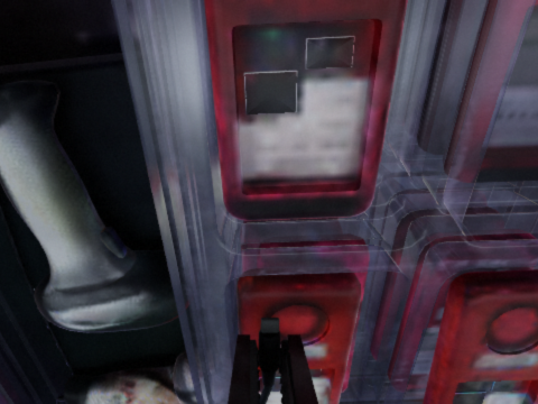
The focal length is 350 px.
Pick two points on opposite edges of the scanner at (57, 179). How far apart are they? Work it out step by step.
Actual size ~ 13.6 cm
Edge pixels: (15, 81), (123, 330)
Size in the image = sqrt((123 - 15)**2 + (330 - 81)**2) = 271 px
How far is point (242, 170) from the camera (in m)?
0.112
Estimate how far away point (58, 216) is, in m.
0.177
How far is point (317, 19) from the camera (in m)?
0.086
